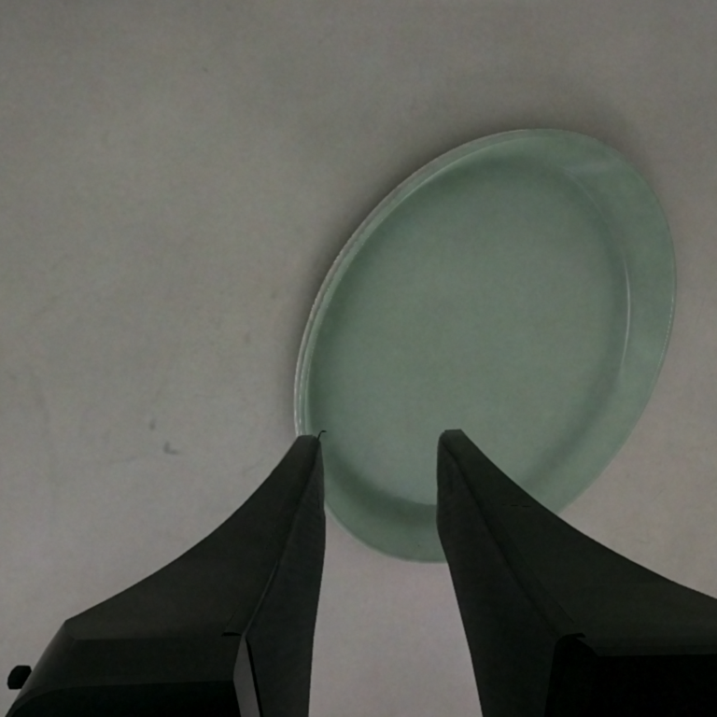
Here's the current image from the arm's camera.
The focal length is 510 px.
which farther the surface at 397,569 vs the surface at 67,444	the surface at 397,569
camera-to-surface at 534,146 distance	18 centimeters
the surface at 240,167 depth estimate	16 centimeters
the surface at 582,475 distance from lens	26 centimeters
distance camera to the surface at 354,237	16 centimeters
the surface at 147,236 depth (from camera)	16 centimeters
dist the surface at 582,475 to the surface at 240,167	22 centimeters
